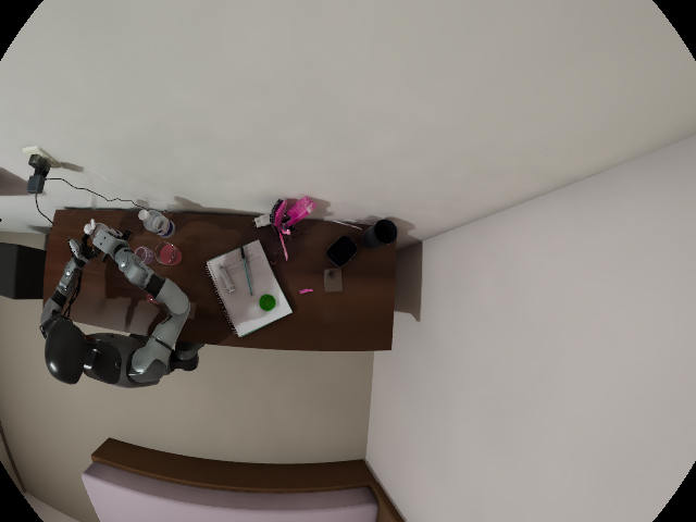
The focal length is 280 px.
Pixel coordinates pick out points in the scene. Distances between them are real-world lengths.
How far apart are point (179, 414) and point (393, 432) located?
1.371 metres

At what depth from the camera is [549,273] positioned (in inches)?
23.31

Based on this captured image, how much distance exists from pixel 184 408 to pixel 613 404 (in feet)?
6.802

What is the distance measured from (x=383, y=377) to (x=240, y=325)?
1046 millimetres

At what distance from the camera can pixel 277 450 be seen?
5.045ft

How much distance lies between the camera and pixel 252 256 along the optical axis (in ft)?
2.979

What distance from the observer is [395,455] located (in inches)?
50.24

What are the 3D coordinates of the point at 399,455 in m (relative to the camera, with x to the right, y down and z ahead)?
(0.281, 1.056, 1.230)

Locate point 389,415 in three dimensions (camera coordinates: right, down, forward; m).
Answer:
(0.244, 0.902, 1.425)

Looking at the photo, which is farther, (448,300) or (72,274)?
(448,300)

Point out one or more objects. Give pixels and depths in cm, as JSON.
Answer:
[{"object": "white spiral notebook", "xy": [261, 278], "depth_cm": 90.9}, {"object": "black tumbler", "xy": [382, 230], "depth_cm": 100.5}, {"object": "clear water bottle", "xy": [161, 223], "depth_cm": 73.0}, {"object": "pink hairbrush", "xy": [307, 207], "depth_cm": 75.4}]

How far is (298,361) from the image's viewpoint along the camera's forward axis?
164.9cm

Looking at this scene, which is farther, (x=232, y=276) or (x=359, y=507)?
(x=359, y=507)

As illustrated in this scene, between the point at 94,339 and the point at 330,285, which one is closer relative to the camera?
the point at 94,339

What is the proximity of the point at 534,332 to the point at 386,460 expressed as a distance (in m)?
1.289

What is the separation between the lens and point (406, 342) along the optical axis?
4.469ft

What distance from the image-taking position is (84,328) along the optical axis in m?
1.260

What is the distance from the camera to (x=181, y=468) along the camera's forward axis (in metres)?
1.199
